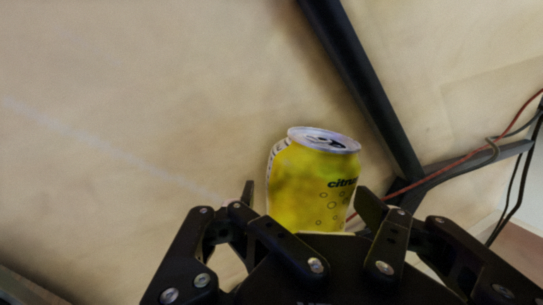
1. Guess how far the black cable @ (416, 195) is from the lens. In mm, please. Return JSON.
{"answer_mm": 218}
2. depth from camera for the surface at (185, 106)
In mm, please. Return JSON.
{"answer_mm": 130}
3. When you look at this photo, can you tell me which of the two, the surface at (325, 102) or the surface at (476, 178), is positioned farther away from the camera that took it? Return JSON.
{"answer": "surface at (476, 178)"}
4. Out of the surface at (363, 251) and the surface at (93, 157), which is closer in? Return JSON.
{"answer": "surface at (363, 251)"}
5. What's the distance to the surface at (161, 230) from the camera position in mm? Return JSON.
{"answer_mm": 162}
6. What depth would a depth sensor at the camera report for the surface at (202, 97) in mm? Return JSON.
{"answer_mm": 131}
